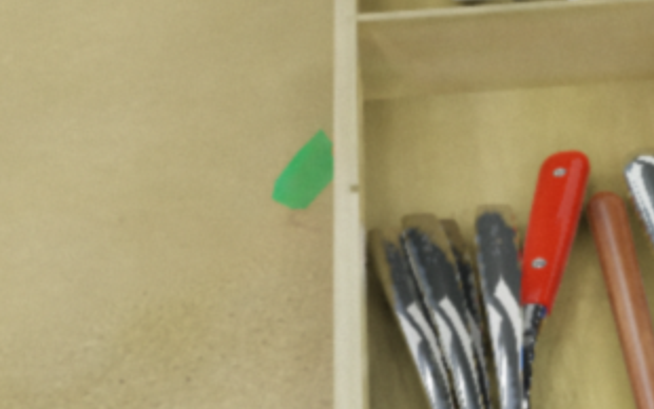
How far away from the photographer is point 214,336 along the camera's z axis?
696mm

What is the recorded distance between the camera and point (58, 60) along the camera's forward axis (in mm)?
869

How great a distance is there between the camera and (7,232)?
76.0 centimetres

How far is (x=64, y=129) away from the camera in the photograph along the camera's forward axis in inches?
32.30

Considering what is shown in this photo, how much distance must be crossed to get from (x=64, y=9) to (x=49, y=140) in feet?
0.398

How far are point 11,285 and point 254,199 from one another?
0.120 metres

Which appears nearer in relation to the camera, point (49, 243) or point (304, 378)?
point (304, 378)

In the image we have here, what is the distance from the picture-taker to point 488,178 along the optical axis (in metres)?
0.570

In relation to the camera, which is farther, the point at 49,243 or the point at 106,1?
the point at 106,1

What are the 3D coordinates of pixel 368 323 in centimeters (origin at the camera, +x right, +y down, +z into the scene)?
(1.3, 3.8, 51.8)

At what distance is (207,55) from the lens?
861mm

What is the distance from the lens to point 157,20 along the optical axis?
2.927ft

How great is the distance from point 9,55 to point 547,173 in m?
0.412

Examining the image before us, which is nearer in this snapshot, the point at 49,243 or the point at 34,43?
the point at 49,243

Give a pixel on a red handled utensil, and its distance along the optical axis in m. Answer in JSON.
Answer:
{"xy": [568, 169], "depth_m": 0.552}

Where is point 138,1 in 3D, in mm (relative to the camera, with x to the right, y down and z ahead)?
(-105, -113, 909)

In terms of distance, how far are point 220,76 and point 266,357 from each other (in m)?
0.210

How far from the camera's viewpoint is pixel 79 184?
785mm
